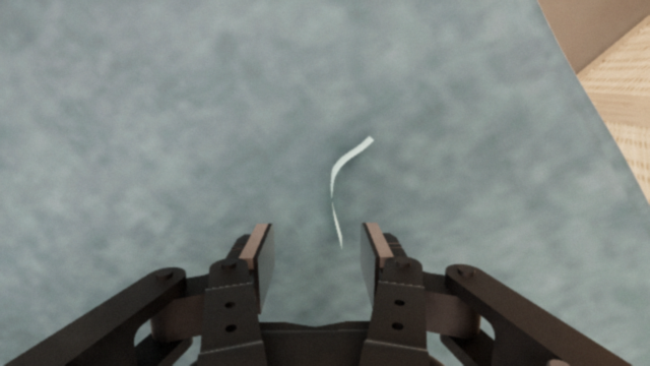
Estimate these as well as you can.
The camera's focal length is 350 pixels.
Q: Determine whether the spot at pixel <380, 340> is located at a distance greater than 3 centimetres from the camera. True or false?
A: true
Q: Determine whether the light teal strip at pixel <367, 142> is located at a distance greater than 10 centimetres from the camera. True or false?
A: true
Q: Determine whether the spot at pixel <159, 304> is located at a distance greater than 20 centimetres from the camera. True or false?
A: false
